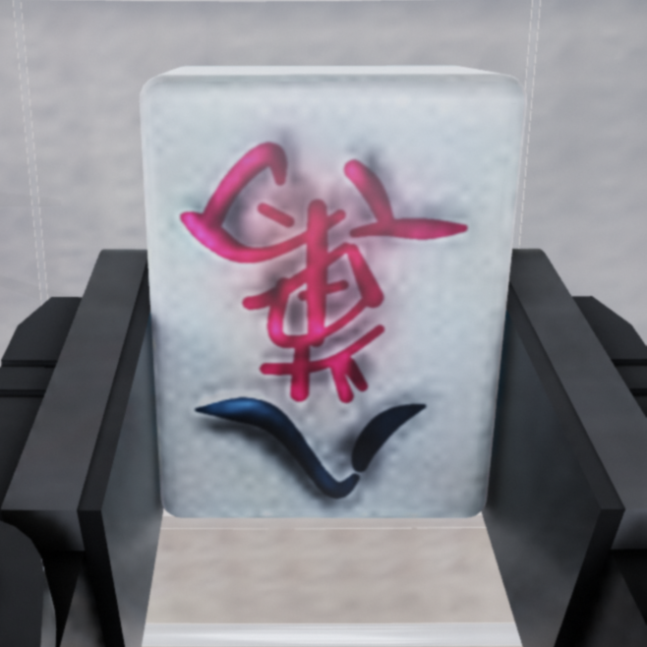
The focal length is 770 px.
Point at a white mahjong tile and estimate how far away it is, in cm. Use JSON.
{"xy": [352, 396], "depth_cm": 7.1}
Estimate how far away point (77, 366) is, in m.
0.063
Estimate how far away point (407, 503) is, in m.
0.074
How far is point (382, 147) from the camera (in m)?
0.064
